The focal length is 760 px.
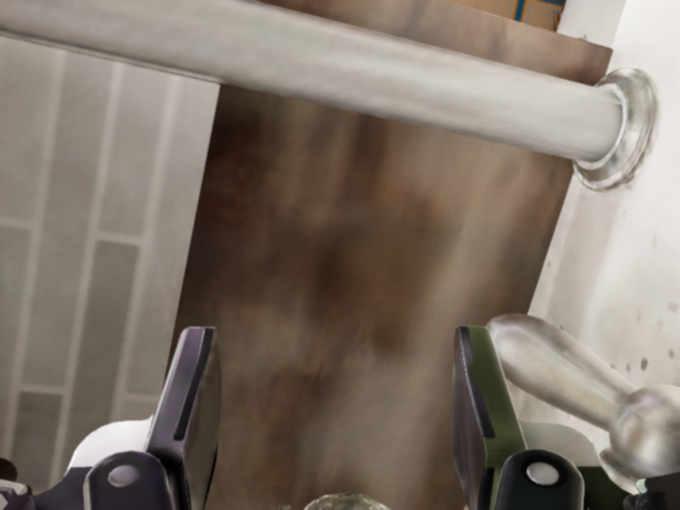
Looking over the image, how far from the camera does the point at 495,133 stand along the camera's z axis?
260 millimetres

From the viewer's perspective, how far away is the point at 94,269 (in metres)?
0.243

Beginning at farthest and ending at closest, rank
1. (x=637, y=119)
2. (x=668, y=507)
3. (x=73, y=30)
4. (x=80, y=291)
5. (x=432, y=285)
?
(x=432, y=285) > (x=637, y=119) > (x=80, y=291) > (x=73, y=30) > (x=668, y=507)

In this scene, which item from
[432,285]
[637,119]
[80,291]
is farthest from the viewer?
[432,285]

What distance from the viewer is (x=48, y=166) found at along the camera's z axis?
0.752 ft

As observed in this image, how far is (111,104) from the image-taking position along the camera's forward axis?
228mm

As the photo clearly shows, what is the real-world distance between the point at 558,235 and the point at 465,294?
0.044m

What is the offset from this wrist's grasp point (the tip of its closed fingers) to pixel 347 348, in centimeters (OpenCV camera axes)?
(0.4, 1.5, 14.3)

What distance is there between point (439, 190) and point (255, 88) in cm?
8.9

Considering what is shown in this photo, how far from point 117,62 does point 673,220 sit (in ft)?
0.599

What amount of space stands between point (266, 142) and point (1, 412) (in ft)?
0.416

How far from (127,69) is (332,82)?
0.062m

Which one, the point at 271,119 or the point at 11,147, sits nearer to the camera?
the point at 11,147

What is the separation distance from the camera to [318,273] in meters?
0.290

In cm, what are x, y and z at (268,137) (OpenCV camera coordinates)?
(-2.5, -4.2, 26.9)

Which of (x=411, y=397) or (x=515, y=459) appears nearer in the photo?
(x=515, y=459)

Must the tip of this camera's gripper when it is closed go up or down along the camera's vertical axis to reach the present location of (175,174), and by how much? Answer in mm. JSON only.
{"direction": "up", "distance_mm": 47}

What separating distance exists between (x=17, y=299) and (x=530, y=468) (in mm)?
183

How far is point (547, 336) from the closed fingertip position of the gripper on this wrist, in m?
0.078

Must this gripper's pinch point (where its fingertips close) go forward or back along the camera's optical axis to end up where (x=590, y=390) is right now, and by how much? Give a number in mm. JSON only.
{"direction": "forward", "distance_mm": 35}

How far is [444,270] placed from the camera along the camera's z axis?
304 mm

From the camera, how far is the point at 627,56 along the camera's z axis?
0.284 metres

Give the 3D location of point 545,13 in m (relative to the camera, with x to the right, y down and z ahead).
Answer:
(0.371, -0.435, 1.368)

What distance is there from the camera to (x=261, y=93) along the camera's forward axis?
0.263 meters

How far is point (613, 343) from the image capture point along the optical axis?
0.877ft

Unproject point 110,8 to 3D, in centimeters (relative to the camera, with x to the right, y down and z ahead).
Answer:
(-6.5, -6.9, 21.4)

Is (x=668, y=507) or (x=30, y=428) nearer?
(x=668, y=507)
